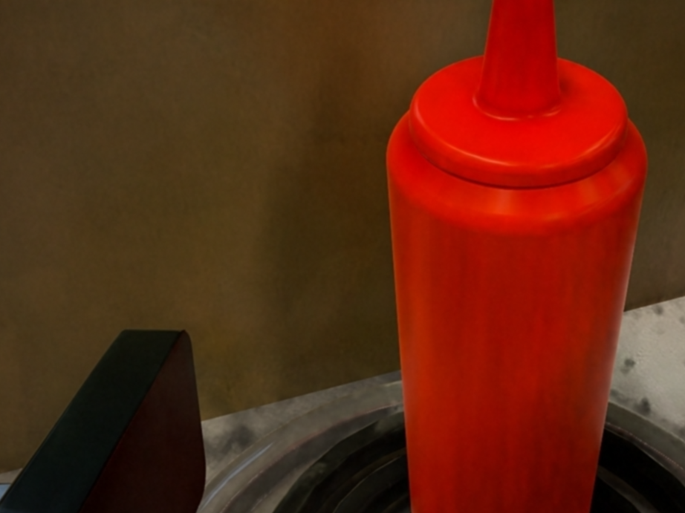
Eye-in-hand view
Is the spot at (72, 180) on the gripper's right or left side?
A) left
B) right
-> A)
I need the distance from the fingertips to the spot at (108, 167).
A) 22.1 centimetres
B) 14.3 centimetres
C) 34.3 centimetres
D) 9.2 centimetres
-> D)
do i go right to grab the spot at (82, 76)?
A) No
B) Yes
-> A)
How far to go forward till I'm level with the spot at (82, 76)?
A) 5.8 centimetres
B) 2.8 centimetres
-> A)
How far in front of the end effector tip, along its axis, is the spot at (72, 180)?
A) 6.2 centimetres
B) 13.1 centimetres
-> A)
As the gripper's camera sees it, which way, up or down, to aim at the spot at (82, 76)?
A) down
B) up
-> B)
